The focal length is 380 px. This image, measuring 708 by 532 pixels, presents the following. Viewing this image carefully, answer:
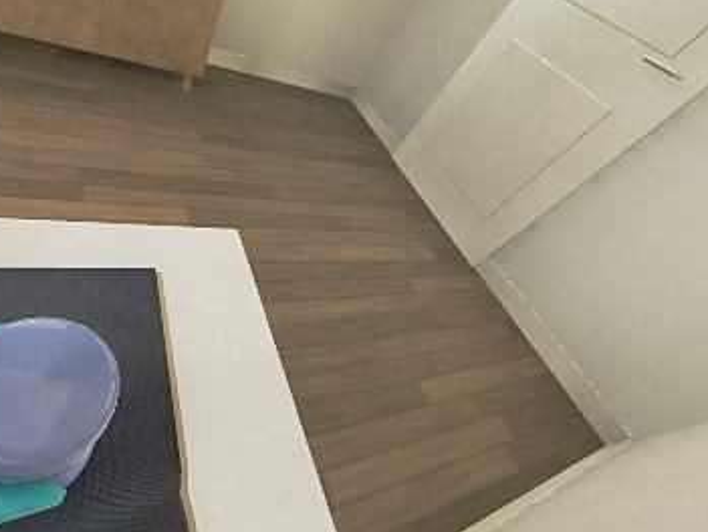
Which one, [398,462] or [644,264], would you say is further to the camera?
[644,264]

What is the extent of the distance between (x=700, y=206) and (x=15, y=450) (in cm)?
198.3

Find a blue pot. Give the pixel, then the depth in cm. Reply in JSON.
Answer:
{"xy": [47, 373], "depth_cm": 13.6}

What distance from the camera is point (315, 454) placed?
1.072 meters

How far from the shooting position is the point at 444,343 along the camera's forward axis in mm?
1688

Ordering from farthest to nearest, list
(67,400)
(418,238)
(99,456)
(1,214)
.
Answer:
(418,238)
(1,214)
(99,456)
(67,400)

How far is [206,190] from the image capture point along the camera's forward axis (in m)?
1.442

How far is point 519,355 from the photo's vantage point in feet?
6.312

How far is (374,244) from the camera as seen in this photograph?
1.853 m

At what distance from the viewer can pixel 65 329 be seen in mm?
151

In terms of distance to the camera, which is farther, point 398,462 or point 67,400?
point 398,462

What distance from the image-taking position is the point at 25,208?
0.938 metres

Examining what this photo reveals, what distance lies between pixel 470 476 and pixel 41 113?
2.004 meters

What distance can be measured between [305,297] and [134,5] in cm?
143.5

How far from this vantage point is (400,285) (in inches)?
69.64

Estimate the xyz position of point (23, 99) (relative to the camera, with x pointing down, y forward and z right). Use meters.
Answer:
(-0.664, 1.162, -1.323)

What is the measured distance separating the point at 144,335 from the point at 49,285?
0.083 metres

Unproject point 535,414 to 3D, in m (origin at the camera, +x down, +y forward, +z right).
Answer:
(0.565, 1.728, 0.626)
